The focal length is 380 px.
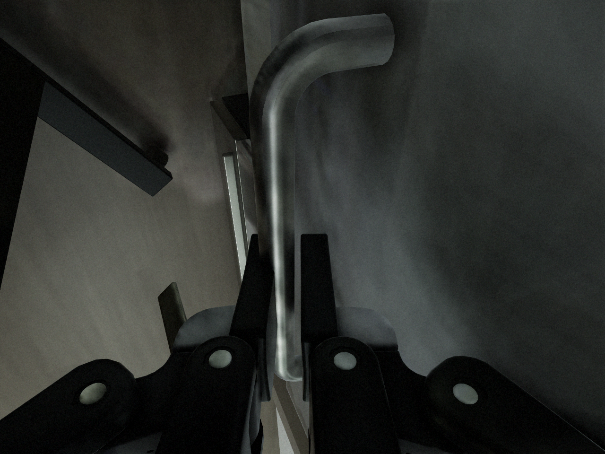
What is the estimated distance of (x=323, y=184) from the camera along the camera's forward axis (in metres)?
0.13

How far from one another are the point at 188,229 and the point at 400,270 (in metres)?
0.93

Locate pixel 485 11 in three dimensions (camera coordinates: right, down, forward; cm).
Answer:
(2.7, -3.2, 5.6)

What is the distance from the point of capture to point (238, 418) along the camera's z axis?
5.6cm

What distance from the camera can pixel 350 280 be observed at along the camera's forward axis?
0.13m

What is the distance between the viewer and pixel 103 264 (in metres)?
0.93

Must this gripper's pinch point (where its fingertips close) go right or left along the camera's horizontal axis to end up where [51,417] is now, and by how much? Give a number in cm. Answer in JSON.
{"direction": "left", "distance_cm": 3.3}

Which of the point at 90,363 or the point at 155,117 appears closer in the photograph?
the point at 90,363

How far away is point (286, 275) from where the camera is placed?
91mm

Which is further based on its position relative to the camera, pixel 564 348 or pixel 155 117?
pixel 155 117

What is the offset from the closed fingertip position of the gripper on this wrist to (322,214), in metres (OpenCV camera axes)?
(0.011, -0.015, 0.026)

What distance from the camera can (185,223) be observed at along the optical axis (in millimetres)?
956

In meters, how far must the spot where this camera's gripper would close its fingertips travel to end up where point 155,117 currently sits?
0.77

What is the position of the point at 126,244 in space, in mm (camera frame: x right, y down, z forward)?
(-428, 42, 921)

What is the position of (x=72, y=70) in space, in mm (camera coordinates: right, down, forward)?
(-407, -277, 670)

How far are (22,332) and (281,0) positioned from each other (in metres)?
1.13

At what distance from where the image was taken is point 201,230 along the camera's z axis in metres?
0.99

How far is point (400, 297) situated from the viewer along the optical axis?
0.10 meters

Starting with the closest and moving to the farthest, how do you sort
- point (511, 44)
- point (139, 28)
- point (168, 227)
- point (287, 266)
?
point (511, 44) → point (287, 266) → point (139, 28) → point (168, 227)

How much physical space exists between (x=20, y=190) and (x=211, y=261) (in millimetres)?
719

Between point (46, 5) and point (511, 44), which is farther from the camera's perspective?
point (46, 5)

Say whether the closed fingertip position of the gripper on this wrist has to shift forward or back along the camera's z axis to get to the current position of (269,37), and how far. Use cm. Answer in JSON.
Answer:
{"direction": "forward", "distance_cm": 42.1}

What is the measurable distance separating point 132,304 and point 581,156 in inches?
44.60

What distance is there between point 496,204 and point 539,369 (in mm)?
29

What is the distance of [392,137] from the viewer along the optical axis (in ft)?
0.28

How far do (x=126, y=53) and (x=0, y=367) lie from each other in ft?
2.87

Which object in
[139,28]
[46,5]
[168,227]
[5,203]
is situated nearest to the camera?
[5,203]
